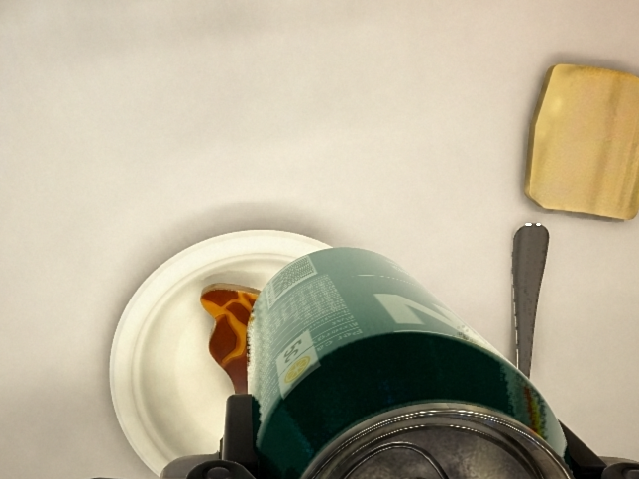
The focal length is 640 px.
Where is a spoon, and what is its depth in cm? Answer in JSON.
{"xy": [529, 258], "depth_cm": 33.4}
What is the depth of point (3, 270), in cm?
33.0
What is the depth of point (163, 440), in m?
0.339
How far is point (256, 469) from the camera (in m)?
0.122
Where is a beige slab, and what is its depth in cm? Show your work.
Location: (582, 121)
Edge pixels: (583, 212), (597, 67)
Size in pixels = sqrt((597 - 583)^2 + (212 - 67)^2) = 146 px
True size ≈ 7.0 cm
Distance = focal length * true size / size in pixels = 640 * 7.0 / 146 = 30.7 cm
